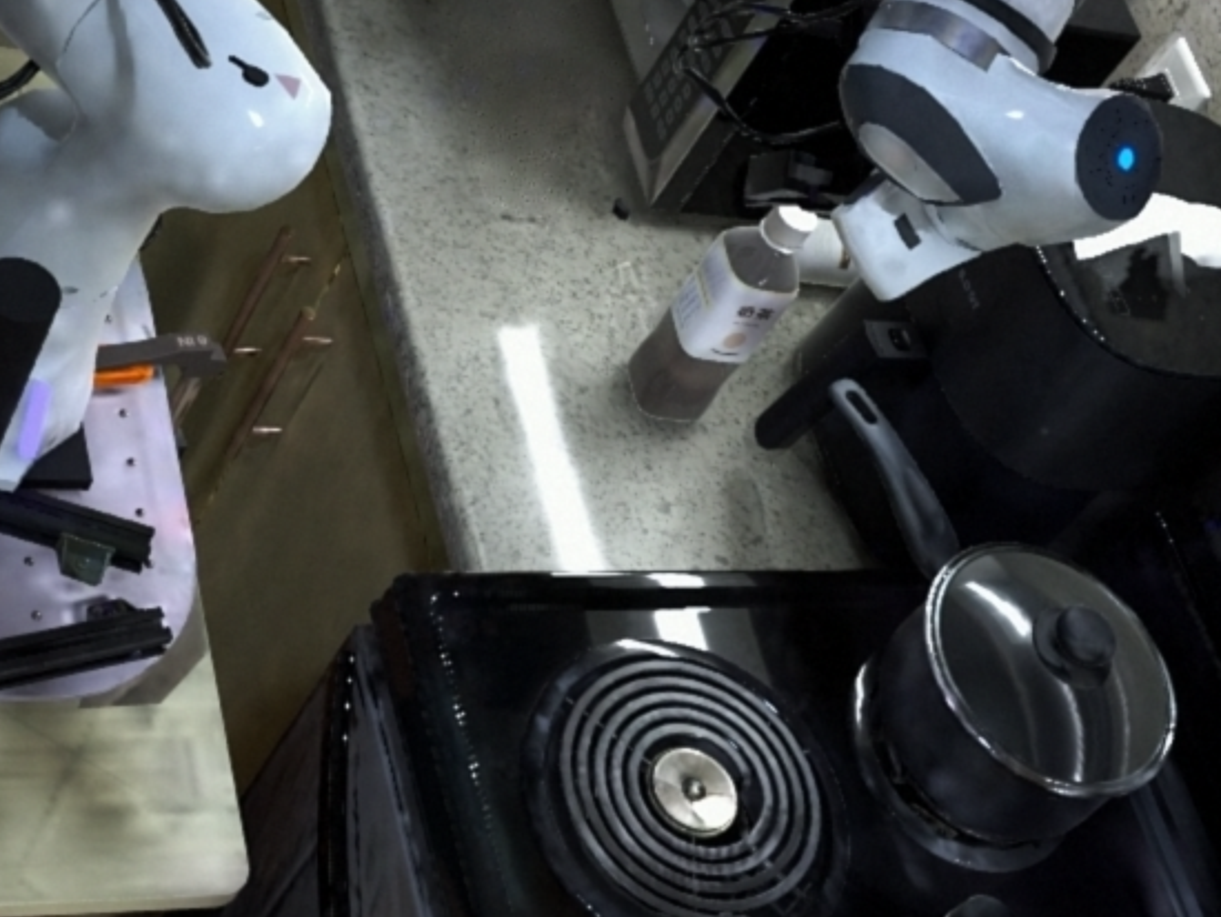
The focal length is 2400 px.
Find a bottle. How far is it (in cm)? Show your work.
Position in the image: (667, 356)
Edges: (677, 295), (752, 351)
Size in the image = sqrt((752 - 677)^2 + (351 - 295)^2) = 94 px
Physical size: about 6.8 cm
Depth = focal length * physical size / size in the image = 2400 * 6.8 / 94 = 173.6 cm
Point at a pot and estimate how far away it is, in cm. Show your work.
Position in the image: (973, 793)
Edges: (883, 651), (1052, 836)
Size in the image = sqrt((1052 - 883)^2 + (836 - 651)^2) = 251 px
Physical size: about 16.8 cm
Depth = focal length * physical size / size in the image = 2400 * 16.8 / 251 = 160.6 cm
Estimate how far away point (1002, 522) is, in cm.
174.5
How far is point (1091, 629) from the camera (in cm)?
157.9
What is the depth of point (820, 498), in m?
1.833
